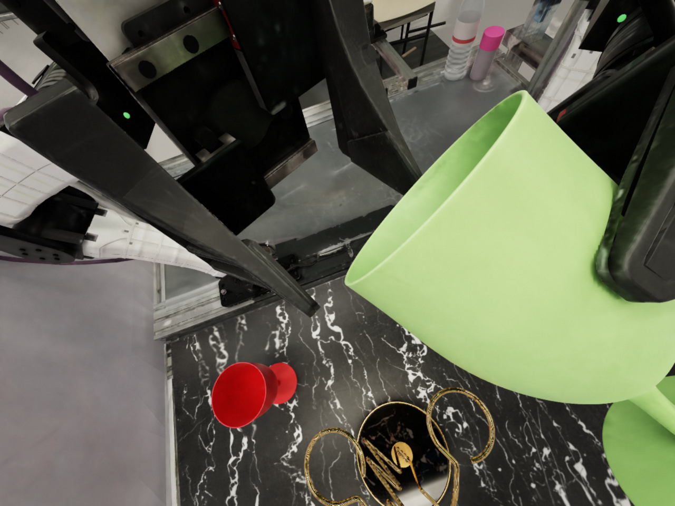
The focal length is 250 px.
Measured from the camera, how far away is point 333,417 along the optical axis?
18.48 inches

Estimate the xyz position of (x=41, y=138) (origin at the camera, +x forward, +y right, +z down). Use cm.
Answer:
(7.2, -8.7, -3.4)

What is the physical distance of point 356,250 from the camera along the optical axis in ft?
1.973

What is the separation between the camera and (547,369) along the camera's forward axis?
64mm

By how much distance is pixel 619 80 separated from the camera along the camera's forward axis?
3.26 inches

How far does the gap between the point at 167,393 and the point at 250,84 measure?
2.175 ft

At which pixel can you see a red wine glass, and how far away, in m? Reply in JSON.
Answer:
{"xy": [232, 399], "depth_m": 0.397}

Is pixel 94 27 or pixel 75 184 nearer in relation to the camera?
pixel 94 27

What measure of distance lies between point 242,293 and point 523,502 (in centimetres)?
63.0

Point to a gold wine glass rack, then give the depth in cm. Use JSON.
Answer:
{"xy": [411, 472], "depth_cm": 40.6}

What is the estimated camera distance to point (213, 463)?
1.534 ft

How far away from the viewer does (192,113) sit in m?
0.124

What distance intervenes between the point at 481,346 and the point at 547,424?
0.548m

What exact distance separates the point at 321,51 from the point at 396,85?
82.9 centimetres

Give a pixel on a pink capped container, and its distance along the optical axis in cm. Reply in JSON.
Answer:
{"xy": [492, 33], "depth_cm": 66.1}

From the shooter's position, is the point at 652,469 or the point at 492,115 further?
the point at 652,469

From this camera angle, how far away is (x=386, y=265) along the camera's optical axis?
2.50 inches

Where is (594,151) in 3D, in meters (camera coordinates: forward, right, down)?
(0.104, 0.109, -0.043)

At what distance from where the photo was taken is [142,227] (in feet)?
1.231

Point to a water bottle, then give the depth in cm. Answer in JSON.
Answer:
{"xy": [475, 8], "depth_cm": 61.5}

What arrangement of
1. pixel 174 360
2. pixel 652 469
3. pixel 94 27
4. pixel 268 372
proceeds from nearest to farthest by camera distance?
pixel 94 27 < pixel 652 469 < pixel 268 372 < pixel 174 360
